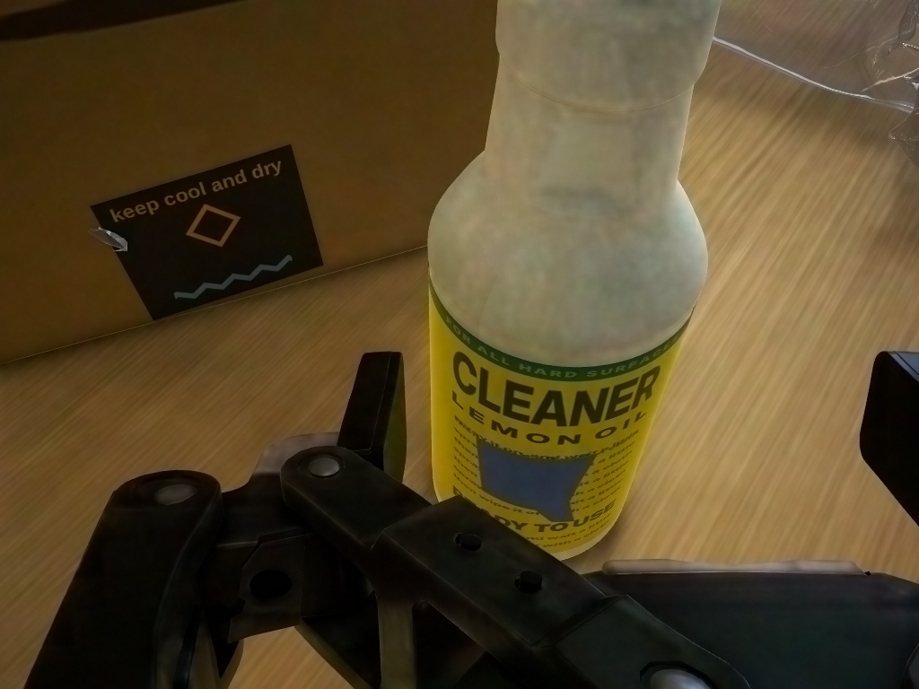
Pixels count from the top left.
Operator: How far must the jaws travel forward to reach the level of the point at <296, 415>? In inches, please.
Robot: In the gripper's forward direction, the gap from the tips to the point at <296, 415> measures 4.6 inches.
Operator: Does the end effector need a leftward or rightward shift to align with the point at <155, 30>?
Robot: The lateral correction needed for the point at <155, 30> is to the left.
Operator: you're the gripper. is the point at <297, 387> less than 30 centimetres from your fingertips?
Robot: yes
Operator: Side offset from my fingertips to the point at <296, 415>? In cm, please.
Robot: Lining my fingers up with the point at <296, 415> takes a sideways move of 9.1 centimetres left.
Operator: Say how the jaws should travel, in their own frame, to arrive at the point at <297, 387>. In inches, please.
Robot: Measured from the fingertips in the gripper frame, the point at <297, 387> lies 3.6 inches left, 2.7 inches down and 5.0 inches forward.
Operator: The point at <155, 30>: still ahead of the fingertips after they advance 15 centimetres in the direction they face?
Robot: no
